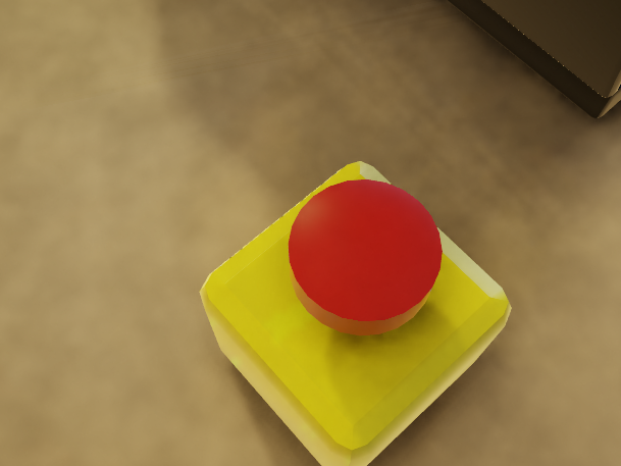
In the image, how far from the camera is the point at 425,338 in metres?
0.206

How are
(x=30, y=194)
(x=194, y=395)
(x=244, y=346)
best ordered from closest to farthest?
(x=244, y=346), (x=194, y=395), (x=30, y=194)

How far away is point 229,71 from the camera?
31.5 centimetres

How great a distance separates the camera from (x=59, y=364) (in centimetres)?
26.3

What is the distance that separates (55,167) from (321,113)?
0.360 ft

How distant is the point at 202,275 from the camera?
10.93 inches

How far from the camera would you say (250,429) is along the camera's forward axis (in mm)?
255

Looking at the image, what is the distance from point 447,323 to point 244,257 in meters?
0.061

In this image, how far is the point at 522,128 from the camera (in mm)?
305

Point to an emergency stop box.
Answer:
(340,288)

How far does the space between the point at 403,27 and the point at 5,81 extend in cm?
17.2

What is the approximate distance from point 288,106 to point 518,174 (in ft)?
0.320

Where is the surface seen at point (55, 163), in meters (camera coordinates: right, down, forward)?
(-0.102, -0.028, 0.297)

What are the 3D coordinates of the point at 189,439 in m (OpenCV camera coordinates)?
(-0.042, 0.071, 0.253)

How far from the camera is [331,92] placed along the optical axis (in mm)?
311

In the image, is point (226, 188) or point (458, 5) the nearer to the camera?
point (226, 188)

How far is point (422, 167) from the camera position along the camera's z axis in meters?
0.297
